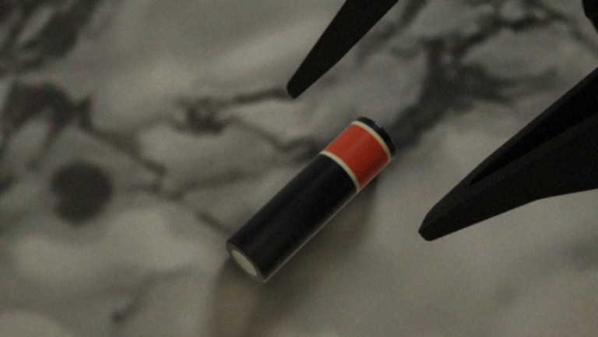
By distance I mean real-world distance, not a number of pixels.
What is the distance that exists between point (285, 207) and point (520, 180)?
0.07m

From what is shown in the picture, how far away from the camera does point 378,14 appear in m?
0.31

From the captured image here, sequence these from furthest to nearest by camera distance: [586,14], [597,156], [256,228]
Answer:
1. [256,228]
2. [597,156]
3. [586,14]

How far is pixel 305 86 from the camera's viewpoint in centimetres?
32.7

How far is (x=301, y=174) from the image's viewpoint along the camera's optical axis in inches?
14.61

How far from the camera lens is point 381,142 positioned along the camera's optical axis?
1.228 feet

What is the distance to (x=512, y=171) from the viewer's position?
0.31 m

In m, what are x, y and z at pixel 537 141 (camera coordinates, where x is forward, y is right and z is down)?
(0.335, 0.054, -0.006)

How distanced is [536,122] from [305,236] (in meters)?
0.07

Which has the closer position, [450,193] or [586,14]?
[586,14]

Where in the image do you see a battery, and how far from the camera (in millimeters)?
[278,243], 362 millimeters

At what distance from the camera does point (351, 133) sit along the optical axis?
14.77 inches

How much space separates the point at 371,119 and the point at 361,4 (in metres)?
0.07

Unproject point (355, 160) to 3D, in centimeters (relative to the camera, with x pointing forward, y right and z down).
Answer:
(37.1, 1.4, -0.2)

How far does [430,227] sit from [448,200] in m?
0.01

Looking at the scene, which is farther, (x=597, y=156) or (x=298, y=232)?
(x=298, y=232)

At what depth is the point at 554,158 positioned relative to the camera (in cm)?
30.3

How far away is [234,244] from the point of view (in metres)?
0.36
